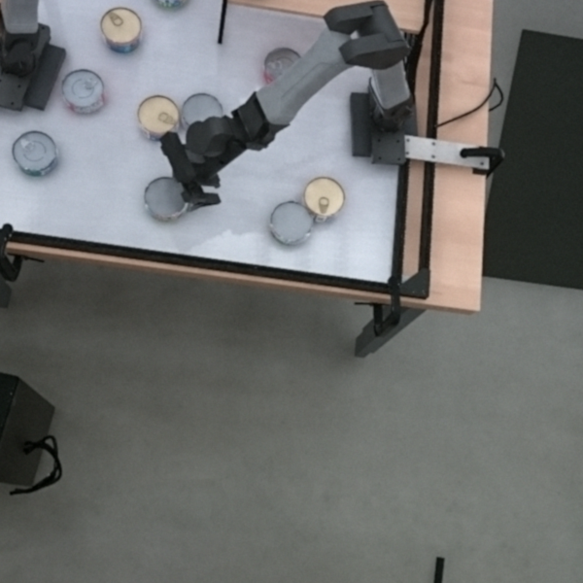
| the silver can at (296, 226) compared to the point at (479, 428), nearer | The silver can at (296, 226). |
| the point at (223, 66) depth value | 5.4 feet. |
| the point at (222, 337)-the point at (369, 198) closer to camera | The point at (369, 198). |
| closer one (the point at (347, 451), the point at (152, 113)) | The point at (152, 113). |
